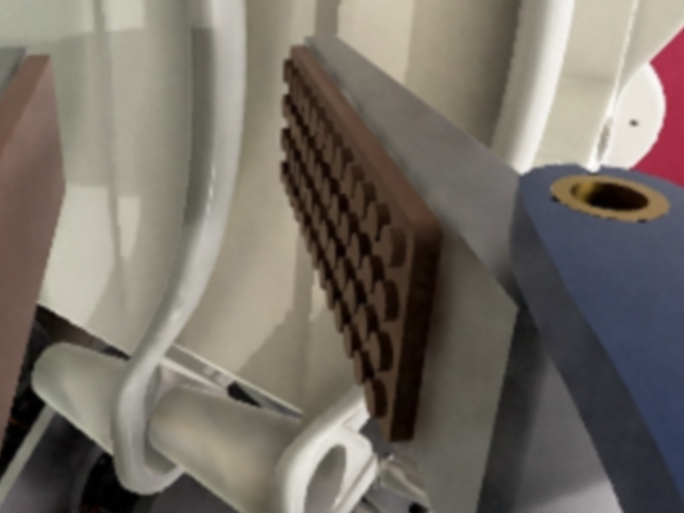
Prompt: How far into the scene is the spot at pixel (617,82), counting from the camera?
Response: Its depth is about 464 mm.

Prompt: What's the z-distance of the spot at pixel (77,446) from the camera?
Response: Looks like 511 mm.

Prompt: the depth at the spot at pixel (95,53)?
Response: I'd estimate 160 mm.

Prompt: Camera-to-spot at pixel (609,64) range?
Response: Depth: 461 mm.

